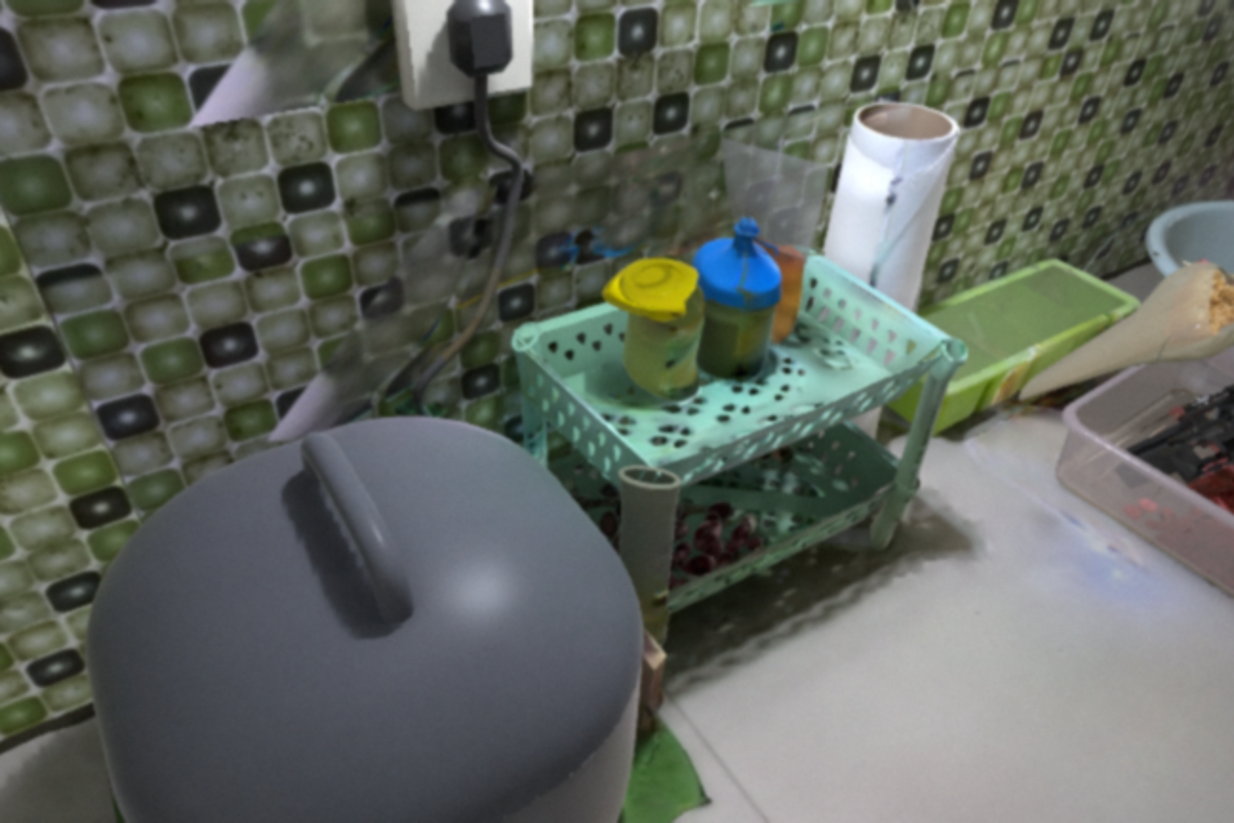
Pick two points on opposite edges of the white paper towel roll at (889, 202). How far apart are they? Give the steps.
Real size ~ 8.1 cm
Edge pixels: (836, 190), (936, 214)
Size in pixels = sqrt((936 - 836)**2 + (214 - 190)**2) = 103 px
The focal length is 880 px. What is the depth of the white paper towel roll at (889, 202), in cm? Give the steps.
Depth = focal length * real size / size in pixels = 880 * 8.1 / 103 = 69.2 cm
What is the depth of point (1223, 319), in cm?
75.5
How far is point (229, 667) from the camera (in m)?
0.388
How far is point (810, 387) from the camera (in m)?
0.657
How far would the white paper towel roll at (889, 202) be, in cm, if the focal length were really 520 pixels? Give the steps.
Depth = focal length * real size / size in pixels = 520 * 8.1 / 103 = 40.9 cm
